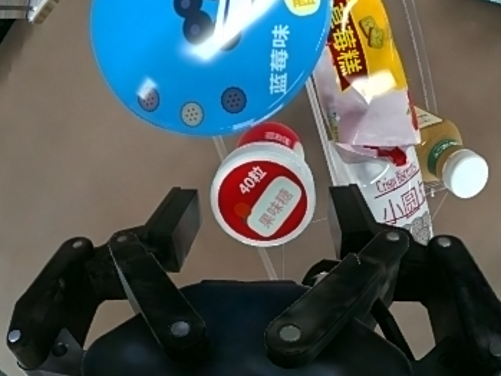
For alignment with point (373, 73), how should the TCP move sideways and vertically in the tool frame? No need to be exact.
Answer: Right by 7cm and up by 6cm.
How far is it, along the gripper's heading, from the fingertips to point (63, 181)? No need to be exact.
Answer: 22cm.
I'm aiming for point (63, 181): left or right from here?
Answer: Left.
Along the approach direction, how far is point (373, 73) past the fingertips? No need to be exact.
Answer: 4cm.
